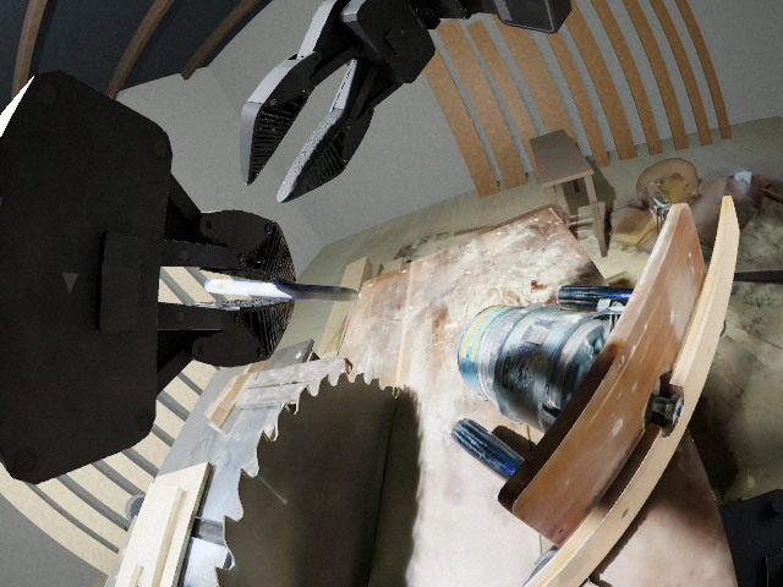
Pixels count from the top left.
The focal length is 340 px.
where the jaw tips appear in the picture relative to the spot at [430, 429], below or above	above
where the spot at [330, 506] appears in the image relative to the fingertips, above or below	below
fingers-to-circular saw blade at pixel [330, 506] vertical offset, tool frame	down 0.214 meters
